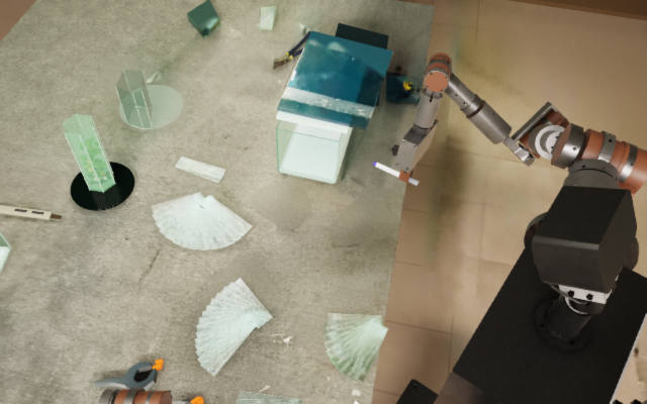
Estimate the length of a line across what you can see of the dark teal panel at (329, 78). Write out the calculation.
Actual size: about 25.7 cm
Opposite edges: (294, 70), (379, 91)
Size in pixels = sqrt((379 - 294)^2 + (91 - 70)^2) = 88 px
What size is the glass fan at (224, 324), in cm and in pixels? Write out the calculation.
Actual size: about 19.7 cm
Opposite edges: (197, 353), (254, 295)
Size in pixels = sqrt((254 - 197)^2 + (353 - 295)^2) = 81 px
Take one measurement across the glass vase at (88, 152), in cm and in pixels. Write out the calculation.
Actual size: about 7.7 cm
Opposite edges: (75, 158), (103, 147)
Size in pixels = sqrt((103 - 75)^2 + (158 - 147)^2) = 30 px
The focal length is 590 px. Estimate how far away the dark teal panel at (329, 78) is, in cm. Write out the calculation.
Depth = focal length * actual size / size in pixels = 590 * 25.7 / 88 = 172.3 cm
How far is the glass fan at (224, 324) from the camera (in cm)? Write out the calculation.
Depth = focal length * actual size / size in pixels = 590 * 19.7 / 81 = 143.5 cm
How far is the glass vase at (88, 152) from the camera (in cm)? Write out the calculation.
Depth = focal length * actual size / size in pixels = 590 * 7.7 / 30 = 151.4 cm
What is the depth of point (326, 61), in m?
1.729
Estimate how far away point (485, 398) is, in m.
0.731
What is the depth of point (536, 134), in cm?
126.8
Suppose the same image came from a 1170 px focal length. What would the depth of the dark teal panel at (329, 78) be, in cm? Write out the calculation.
Depth = focal length * actual size / size in pixels = 1170 * 25.7 / 88 = 341.7 cm
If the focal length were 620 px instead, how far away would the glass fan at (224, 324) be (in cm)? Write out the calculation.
Depth = focal length * actual size / size in pixels = 620 * 19.7 / 81 = 150.8 cm
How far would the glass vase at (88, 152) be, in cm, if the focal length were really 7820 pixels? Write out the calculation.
Depth = focal length * actual size / size in pixels = 7820 * 7.7 / 30 = 2007.1 cm
